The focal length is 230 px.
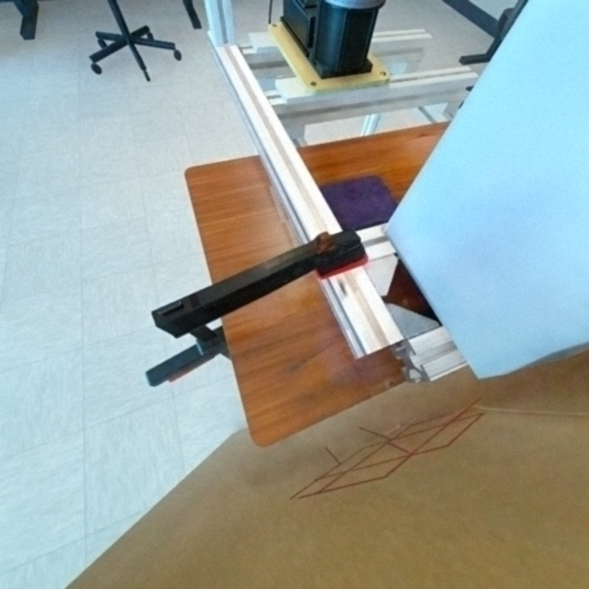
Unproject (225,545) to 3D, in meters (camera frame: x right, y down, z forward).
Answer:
(-0.046, 0.167, 0.150)

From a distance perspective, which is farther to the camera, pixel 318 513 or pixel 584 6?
pixel 318 513

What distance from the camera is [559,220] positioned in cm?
11.5

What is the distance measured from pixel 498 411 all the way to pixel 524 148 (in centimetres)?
19.2

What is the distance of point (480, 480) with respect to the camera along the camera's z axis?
0.118 m

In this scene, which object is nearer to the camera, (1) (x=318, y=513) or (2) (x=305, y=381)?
(1) (x=318, y=513)

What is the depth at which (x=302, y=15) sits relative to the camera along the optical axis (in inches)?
13.37

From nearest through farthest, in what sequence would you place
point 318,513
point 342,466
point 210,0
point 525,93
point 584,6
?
point 584,6 < point 525,93 < point 318,513 < point 342,466 < point 210,0

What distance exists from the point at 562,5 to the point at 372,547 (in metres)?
0.248

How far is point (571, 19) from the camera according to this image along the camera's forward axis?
0.304ft

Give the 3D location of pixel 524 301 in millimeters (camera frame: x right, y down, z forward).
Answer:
(143, 4, 141)

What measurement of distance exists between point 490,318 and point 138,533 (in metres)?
0.383

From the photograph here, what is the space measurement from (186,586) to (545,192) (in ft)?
0.941

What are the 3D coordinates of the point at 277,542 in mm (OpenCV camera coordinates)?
(-10, 146, 132)

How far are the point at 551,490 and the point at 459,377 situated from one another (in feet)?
0.946

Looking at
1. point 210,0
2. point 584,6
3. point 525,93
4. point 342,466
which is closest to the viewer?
point 584,6

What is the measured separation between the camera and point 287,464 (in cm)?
26.1

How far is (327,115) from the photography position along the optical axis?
0.381 m

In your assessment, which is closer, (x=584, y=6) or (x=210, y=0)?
(x=584, y=6)

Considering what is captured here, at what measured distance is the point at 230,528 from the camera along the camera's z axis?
168mm

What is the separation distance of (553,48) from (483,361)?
185mm

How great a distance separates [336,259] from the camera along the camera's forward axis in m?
0.227

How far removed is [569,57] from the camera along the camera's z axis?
0.096 m
